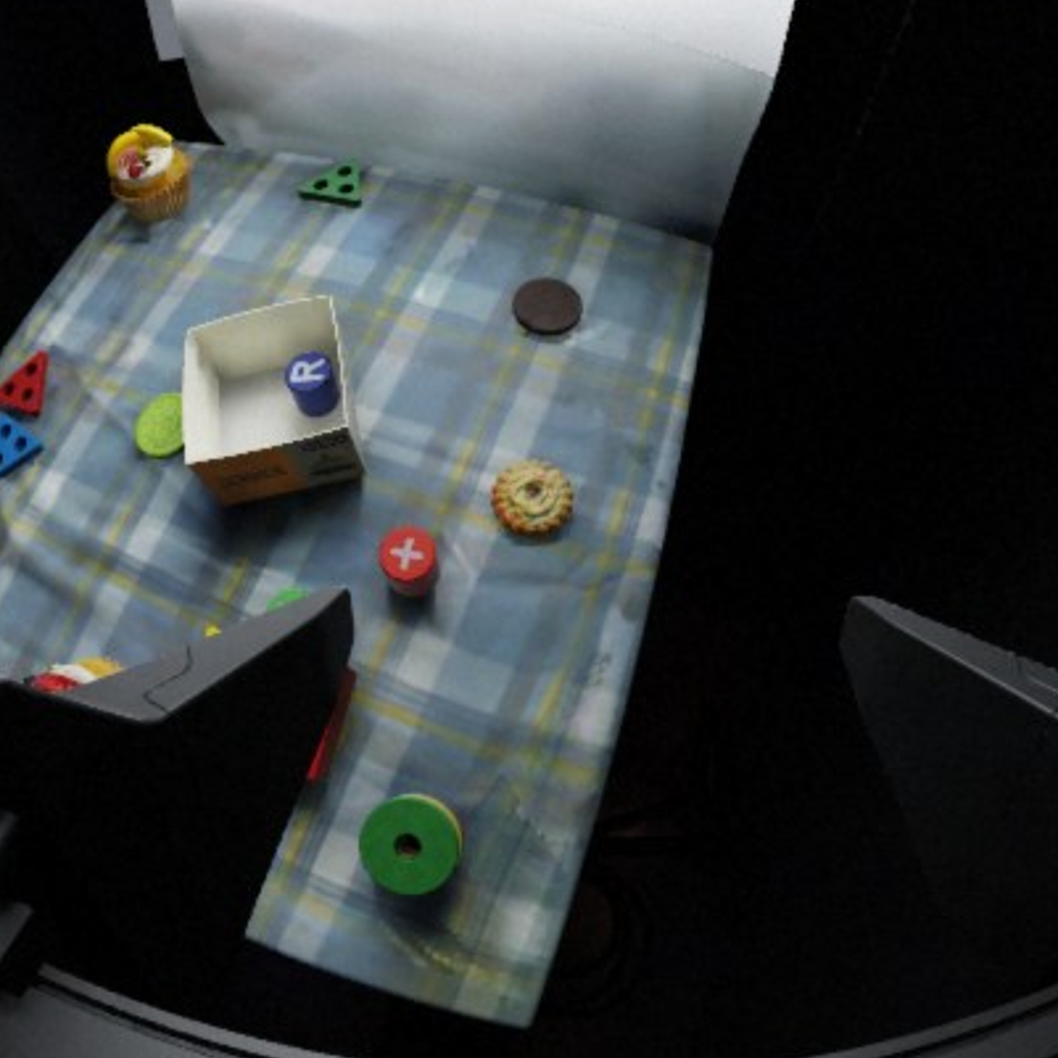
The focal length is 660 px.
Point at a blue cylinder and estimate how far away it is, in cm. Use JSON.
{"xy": [310, 378], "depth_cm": 35.5}
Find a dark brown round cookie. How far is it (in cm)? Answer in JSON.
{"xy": [565, 307], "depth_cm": 41.3}
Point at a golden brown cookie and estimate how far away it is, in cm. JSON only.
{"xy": [521, 505], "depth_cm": 35.0}
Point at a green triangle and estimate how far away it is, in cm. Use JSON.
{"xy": [352, 199], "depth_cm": 45.0}
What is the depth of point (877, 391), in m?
0.684
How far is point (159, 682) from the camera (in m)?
0.065
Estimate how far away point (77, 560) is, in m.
0.334
